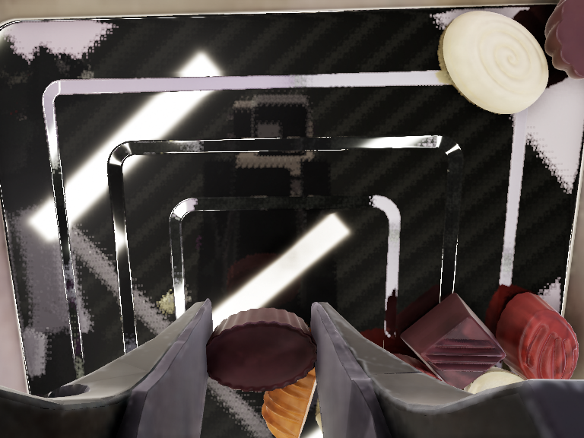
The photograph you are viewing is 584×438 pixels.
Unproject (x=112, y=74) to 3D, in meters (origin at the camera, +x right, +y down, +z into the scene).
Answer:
(-0.066, -0.053, 0.152)

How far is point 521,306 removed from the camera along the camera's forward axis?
0.170 metres

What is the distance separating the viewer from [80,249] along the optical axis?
0.163 meters

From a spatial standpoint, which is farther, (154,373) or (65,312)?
(65,312)

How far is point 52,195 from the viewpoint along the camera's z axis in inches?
6.28

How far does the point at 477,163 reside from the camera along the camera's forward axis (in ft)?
0.538

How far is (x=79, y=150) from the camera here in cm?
15.5

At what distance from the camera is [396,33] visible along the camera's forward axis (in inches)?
6.08

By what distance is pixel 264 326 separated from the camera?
13.3cm

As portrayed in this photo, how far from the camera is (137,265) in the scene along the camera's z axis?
6.57 inches

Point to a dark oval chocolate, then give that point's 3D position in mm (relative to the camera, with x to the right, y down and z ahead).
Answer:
(277,340), at (-5, 38, 135)

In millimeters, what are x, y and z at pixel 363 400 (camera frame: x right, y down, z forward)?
(13, 33, 78)

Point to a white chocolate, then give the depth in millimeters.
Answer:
(512, 54), 144 millimeters

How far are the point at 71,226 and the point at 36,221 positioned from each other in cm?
1.4

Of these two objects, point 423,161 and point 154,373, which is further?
point 423,161

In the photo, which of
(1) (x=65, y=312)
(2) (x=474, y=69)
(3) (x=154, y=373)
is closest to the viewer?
(3) (x=154, y=373)

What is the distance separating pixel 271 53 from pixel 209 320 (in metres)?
0.096

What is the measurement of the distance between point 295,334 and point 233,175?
0.064 m

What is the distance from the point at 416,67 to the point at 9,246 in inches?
6.72
